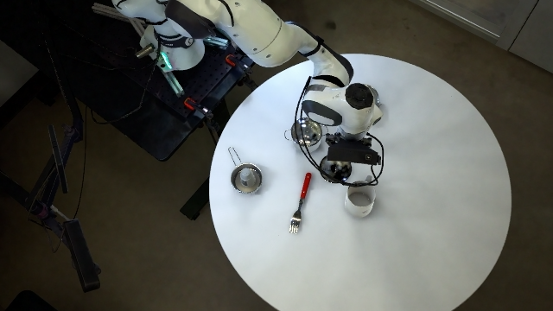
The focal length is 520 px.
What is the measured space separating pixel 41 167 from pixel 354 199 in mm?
1643

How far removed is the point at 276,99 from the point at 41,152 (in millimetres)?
1396

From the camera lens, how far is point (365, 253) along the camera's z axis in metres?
1.510

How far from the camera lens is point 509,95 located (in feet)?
8.236

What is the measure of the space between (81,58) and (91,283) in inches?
37.56

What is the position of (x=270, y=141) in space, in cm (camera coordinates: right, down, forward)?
(-2.1, -4.5, 166.9)

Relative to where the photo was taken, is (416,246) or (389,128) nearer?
(416,246)

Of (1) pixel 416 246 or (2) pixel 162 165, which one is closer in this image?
(1) pixel 416 246

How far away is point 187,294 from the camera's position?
221.7 cm

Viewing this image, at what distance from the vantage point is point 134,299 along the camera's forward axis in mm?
2220

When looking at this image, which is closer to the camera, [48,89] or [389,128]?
[389,128]

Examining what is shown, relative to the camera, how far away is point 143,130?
166.6 cm

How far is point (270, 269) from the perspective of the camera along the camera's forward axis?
150.6 cm

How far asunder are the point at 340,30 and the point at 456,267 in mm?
1576

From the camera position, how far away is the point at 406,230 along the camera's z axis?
5.020 feet

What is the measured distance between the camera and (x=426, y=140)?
164.0cm

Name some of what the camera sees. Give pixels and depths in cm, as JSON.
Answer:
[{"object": "white mug", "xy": [364, 202], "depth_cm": 156.4}, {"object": "small silver pan", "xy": [235, 183], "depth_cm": 161.7}, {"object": "red-handled fork", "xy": [306, 185], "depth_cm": 158.8}]

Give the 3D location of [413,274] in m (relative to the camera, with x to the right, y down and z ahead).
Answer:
(0.387, 0.335, 1.479)
